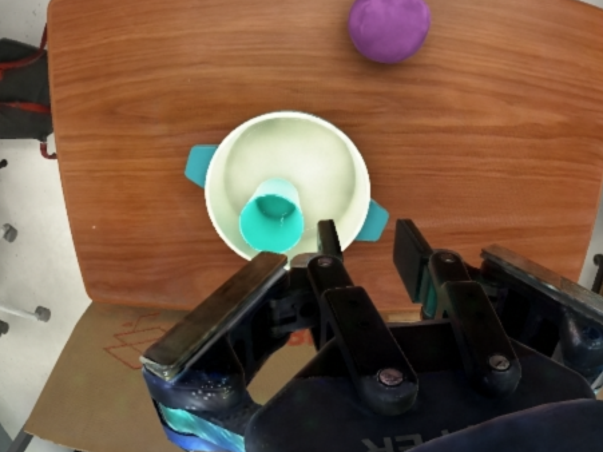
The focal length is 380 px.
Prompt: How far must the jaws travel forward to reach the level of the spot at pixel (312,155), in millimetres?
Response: Approx. 169 millimetres.

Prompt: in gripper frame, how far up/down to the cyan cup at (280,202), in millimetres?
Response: Move 42 millimetres down.

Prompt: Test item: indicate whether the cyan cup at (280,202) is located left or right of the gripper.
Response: It's left for the cyan cup at (280,202).

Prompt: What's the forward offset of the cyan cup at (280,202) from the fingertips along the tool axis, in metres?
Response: Around 0.167 metres forward.

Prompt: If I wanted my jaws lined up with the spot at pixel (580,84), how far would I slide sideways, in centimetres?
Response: About 25.9 centimetres to the right.

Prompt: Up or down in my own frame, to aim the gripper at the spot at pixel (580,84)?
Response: Shift up.

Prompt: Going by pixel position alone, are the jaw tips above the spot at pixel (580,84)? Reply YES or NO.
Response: NO.

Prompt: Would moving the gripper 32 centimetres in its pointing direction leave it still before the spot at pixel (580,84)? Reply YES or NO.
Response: NO

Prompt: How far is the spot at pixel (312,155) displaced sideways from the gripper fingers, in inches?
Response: Roughly 0.6 inches to the left.

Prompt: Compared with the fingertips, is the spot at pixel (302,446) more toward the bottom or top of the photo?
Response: The spot at pixel (302,446) is closer to the bottom edge than the fingertips.

